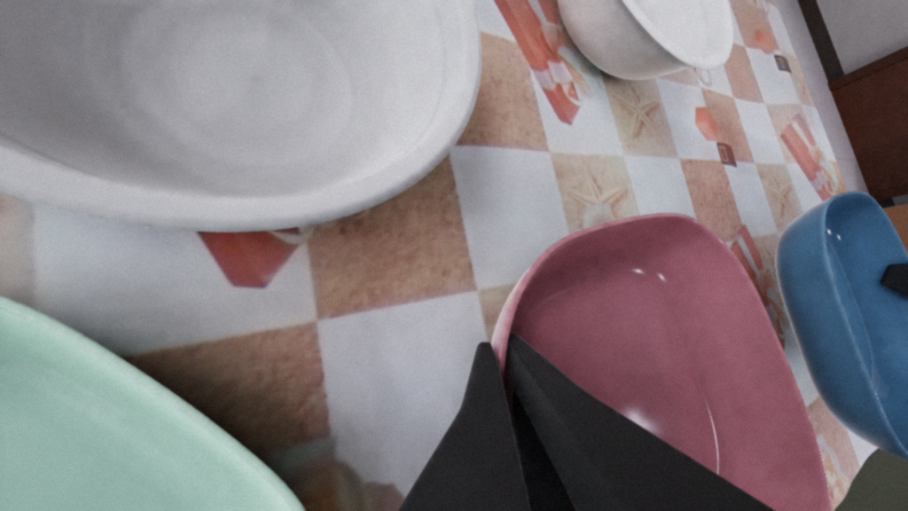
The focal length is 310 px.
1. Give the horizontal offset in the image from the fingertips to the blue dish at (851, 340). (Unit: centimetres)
Right: 17.5 cm.
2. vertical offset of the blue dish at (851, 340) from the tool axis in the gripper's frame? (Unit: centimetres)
Down: 3.4 cm.
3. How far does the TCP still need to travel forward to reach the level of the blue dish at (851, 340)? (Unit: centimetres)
4.8 cm.
